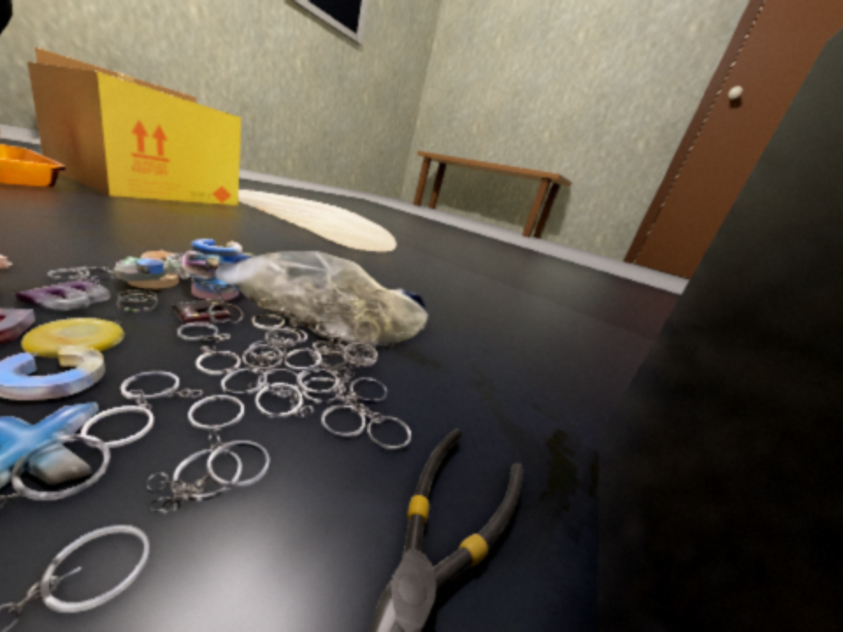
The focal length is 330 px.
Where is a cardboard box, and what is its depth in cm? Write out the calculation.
Position in the image: (71, 107)
Opposite edges: (124, 196), (140, 84)
Size in pixels = sqrt((140 - 124)^2 + (196 - 84)^2) = 113 px
Physical size: about 20.8 cm
Depth = focal length * physical size / size in pixels = 330 * 20.8 / 113 = 60.7 cm
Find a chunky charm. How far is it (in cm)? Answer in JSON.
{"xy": [122, 272], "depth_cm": 29.7}
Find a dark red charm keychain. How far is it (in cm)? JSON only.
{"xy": [204, 308], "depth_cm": 29.2}
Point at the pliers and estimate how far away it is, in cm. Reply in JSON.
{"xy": [403, 604], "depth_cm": 11.6}
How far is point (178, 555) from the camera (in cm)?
12.3
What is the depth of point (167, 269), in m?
0.332
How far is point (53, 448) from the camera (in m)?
0.143
